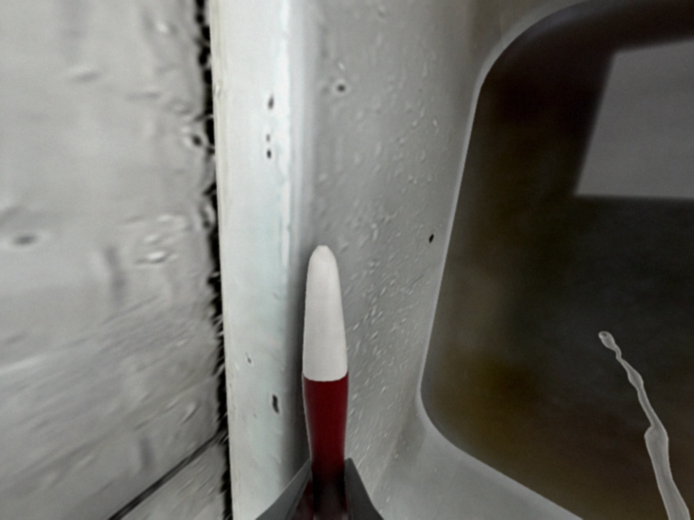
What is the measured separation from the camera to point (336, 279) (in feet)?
0.222

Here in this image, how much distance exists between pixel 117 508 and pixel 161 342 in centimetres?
6.1

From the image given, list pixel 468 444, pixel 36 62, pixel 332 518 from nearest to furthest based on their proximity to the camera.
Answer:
1. pixel 36 62
2. pixel 332 518
3. pixel 468 444

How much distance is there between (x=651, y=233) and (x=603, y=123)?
8.0 cm

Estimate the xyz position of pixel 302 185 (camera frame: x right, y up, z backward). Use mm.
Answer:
(-13, 22, -71)

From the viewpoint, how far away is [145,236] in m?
0.079

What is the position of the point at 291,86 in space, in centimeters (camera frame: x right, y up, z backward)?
(-1.5, 4.6, -6.5)

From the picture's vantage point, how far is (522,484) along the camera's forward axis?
0.759 feet

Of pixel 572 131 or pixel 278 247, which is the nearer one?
pixel 278 247

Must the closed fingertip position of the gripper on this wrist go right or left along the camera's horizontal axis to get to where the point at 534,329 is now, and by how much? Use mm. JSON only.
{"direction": "right", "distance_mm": 163}

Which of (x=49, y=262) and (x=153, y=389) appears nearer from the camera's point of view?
(x=49, y=262)

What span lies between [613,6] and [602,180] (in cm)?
10.5

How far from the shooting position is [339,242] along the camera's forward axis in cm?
8.9

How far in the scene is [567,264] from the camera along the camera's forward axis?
18.6cm

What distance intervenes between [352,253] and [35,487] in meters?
0.116

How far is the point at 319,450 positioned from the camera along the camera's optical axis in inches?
3.08

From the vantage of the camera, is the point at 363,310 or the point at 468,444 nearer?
the point at 363,310

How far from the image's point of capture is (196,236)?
92 mm

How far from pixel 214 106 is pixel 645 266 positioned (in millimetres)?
266

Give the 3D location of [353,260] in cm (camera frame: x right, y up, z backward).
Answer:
(0.3, 0.0, -9.9)

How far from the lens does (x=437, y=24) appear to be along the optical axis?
4.61 inches

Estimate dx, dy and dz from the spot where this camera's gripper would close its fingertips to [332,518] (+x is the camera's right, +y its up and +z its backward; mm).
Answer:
(2, -9, 11)

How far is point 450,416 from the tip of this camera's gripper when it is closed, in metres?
0.211

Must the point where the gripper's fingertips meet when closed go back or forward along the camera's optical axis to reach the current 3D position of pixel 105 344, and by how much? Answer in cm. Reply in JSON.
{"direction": "back", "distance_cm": 2.2}

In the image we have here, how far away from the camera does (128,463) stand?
8.8 cm

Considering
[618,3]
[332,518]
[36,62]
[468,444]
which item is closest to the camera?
[36,62]

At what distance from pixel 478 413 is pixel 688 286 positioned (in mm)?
181
